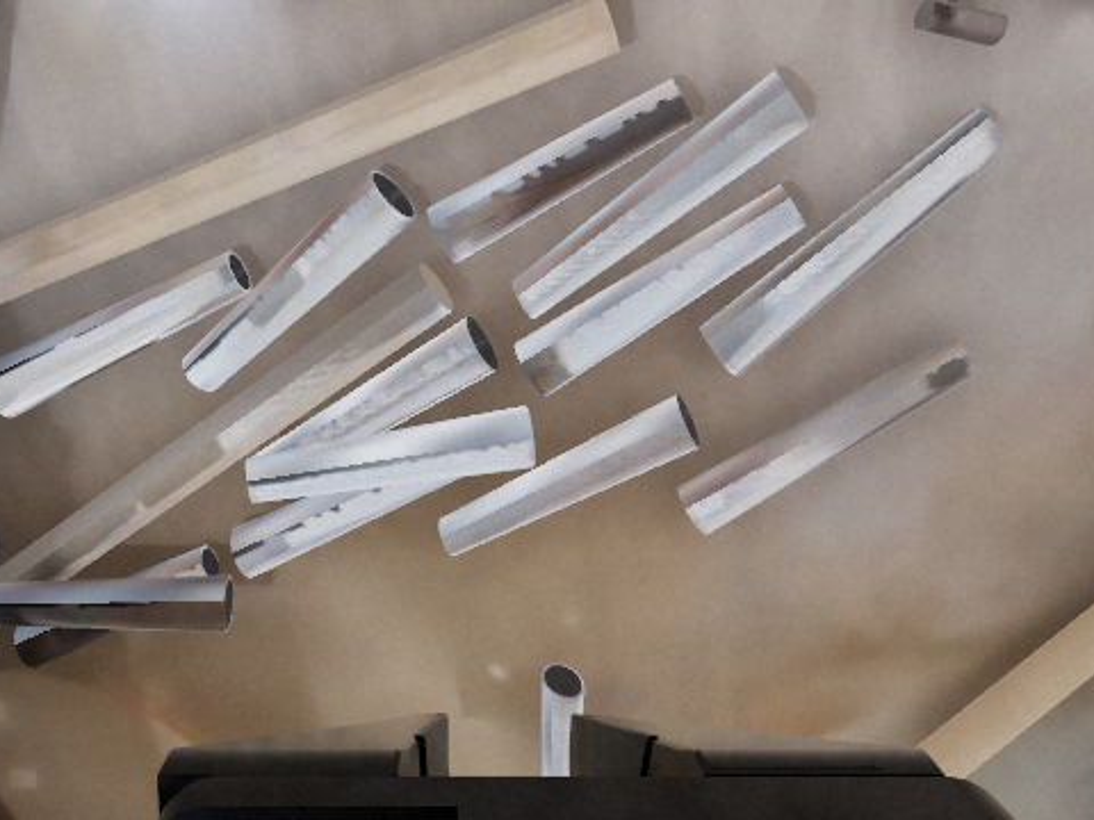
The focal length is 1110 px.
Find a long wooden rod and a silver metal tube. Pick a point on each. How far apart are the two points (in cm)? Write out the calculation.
Long wooden rod: at (147, 219), depth ≈ 14.0 cm
Silver metal tube: at (714, 251), depth ≈ 14.0 cm
Offset in the image plane ≈ 7.2 cm
Depth offset = 14.0 - 14.0 = 0.0 cm
Distance = sqrt(offset in the image plane^2 + depth offset^2) = sqrt(7.2^2 + 0.0^2) = 7.2 cm
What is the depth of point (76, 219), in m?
0.142
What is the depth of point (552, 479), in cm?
15.7
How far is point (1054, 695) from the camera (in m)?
0.168
